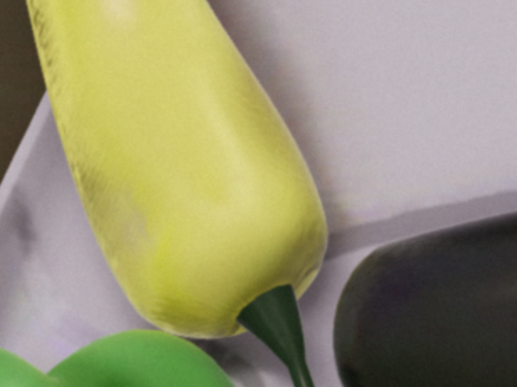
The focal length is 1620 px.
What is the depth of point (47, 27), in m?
0.292
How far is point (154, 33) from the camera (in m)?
0.284
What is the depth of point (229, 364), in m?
0.296
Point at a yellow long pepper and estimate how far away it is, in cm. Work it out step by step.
Pixel: (151, 54)
Endpoints: (113, 275), (318, 193)
Size in pixels = √((318 - 113)² + (275 - 193)²) = 221 px
Real size ≈ 3.8 cm
Depth = focal length · real size / size in pixels = 1620 · 3.8 / 221 = 27.9 cm
